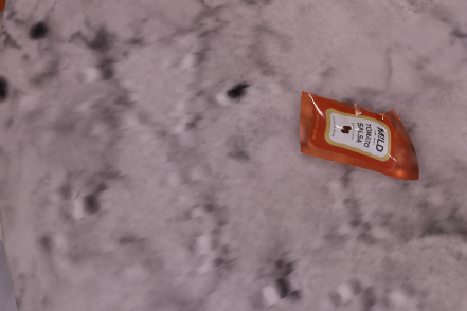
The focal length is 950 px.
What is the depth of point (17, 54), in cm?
60.0
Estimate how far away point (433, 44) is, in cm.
57.7
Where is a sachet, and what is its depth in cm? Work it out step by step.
Pixel: (397, 154)
Opposite edges: (299, 125), (413, 147)
Size in pixels = sqrt((413 - 299)^2 + (147 - 125)^2) = 116 px
Actual size: about 6.7 cm
Distance from the camera = focal length * actual size / size in pixels = 950 * 6.7 / 116 = 54.9 cm
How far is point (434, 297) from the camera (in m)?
0.50
